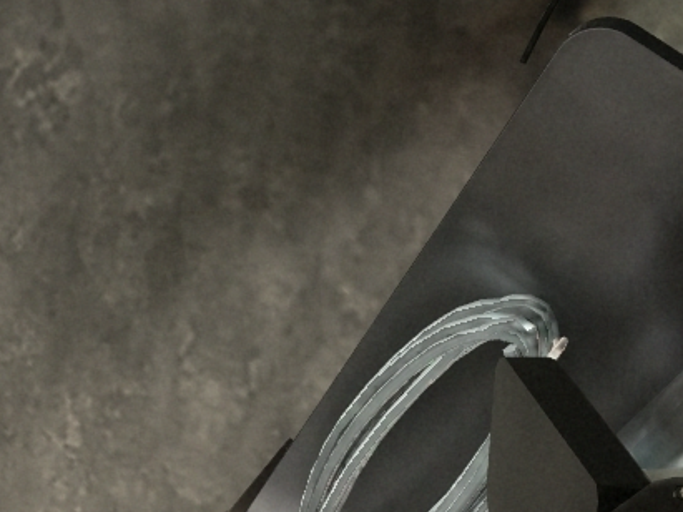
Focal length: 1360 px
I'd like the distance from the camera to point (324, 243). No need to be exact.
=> 1.6 m
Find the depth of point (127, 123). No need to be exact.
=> 1.6 m
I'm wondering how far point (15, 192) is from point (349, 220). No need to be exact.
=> 0.5 m
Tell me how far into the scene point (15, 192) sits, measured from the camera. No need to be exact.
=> 1.7 m
